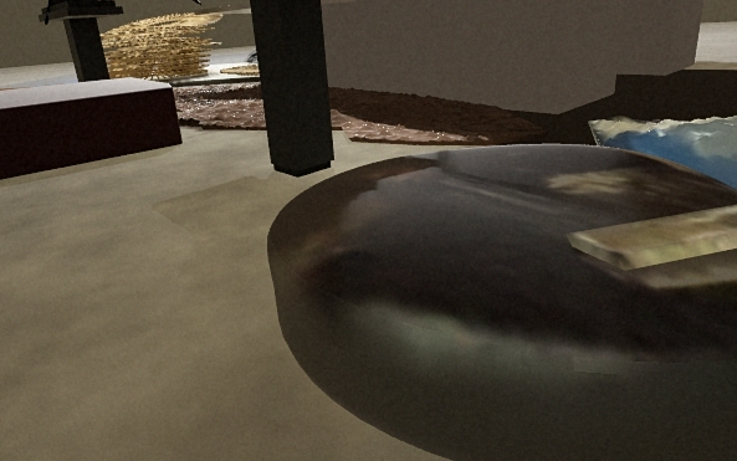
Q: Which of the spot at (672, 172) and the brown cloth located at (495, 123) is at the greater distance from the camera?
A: brown cloth located at (495, 123)
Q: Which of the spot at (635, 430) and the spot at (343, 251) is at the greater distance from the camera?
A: spot at (343, 251)
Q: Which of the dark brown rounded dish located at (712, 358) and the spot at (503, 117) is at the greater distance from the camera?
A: spot at (503, 117)
